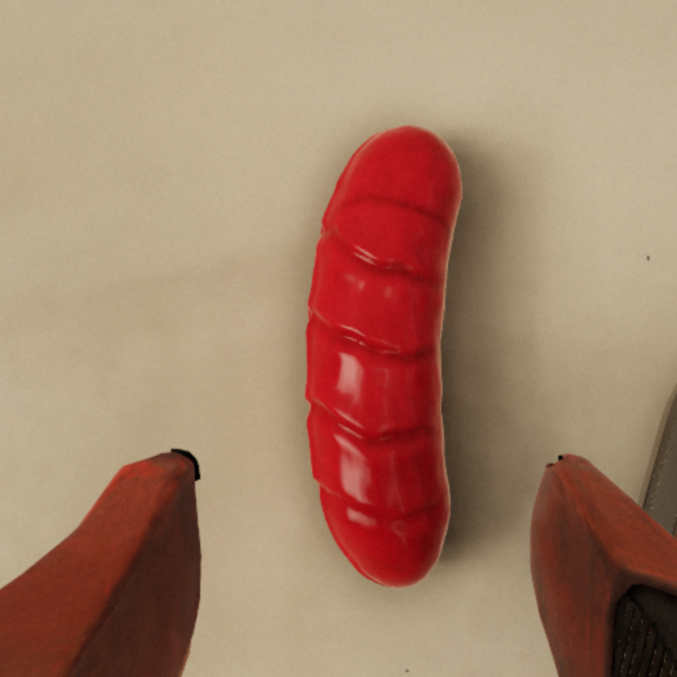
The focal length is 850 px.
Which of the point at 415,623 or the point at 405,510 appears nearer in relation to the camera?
the point at 405,510

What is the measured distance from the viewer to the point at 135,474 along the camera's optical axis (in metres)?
0.111

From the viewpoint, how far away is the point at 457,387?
19.1cm

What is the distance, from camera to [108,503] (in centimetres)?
10.3

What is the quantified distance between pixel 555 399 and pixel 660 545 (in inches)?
3.82

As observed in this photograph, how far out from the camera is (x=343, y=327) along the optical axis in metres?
0.164

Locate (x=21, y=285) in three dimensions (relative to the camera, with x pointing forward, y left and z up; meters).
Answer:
(0.196, 0.073, 0.012)

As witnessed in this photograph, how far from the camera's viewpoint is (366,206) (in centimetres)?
16.9

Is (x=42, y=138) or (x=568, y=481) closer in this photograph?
(x=568, y=481)

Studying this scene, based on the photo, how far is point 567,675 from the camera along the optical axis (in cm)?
10.9

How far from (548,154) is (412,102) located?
3.4 centimetres

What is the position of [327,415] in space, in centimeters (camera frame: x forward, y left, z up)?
(16.7, 0.2, -1.5)

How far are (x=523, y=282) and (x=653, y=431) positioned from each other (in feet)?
0.145

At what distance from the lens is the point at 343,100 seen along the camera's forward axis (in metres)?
0.200

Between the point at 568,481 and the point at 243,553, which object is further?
the point at 243,553

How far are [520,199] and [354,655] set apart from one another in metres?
0.109

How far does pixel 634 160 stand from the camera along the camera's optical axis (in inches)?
7.73
